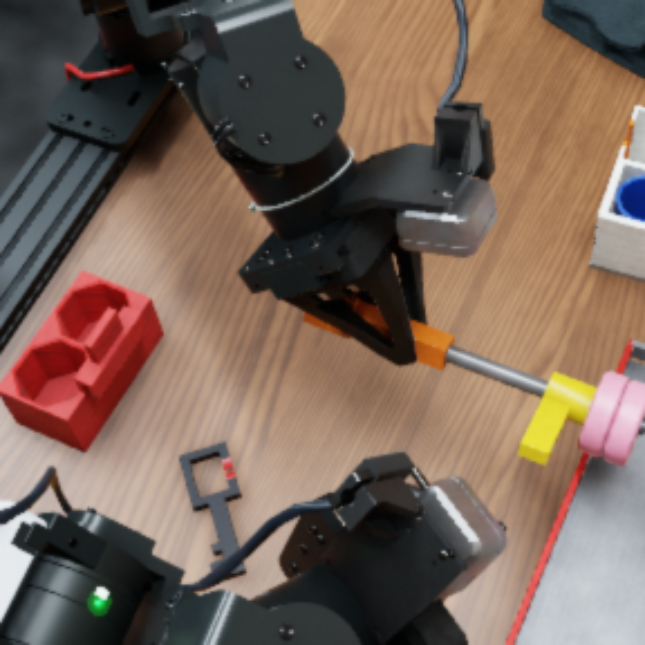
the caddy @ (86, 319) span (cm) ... 11.3
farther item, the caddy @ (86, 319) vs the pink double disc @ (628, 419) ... caddy
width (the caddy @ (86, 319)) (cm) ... 7.1
